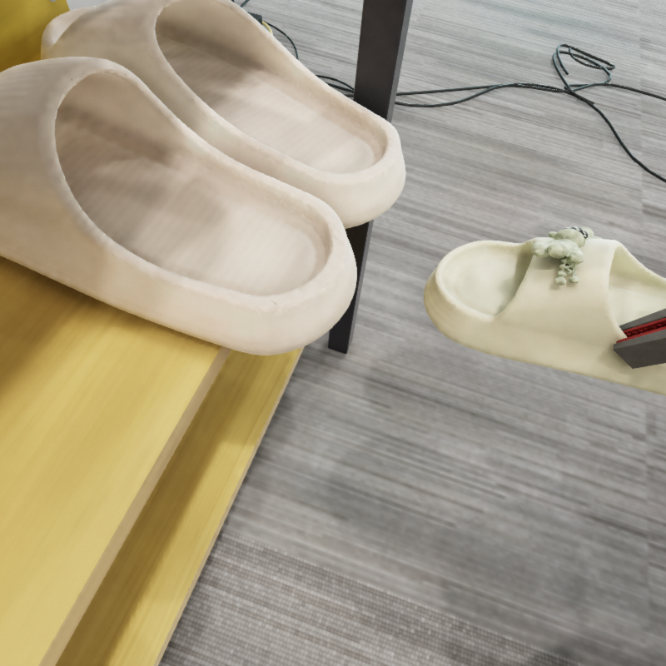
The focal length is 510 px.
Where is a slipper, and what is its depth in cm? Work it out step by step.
Location: (150, 188)
Edges: (88, 295), (170, 111)
Size in pixels = √((170 - 88)² + (295 - 111)²) = 201 px
True size ≈ 11.1 cm
Depth = focal length × true size / size in pixels = 510 × 11.1 / 201 = 28.2 cm
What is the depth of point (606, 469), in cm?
57.4
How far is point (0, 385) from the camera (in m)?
0.23
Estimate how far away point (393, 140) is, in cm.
31.2
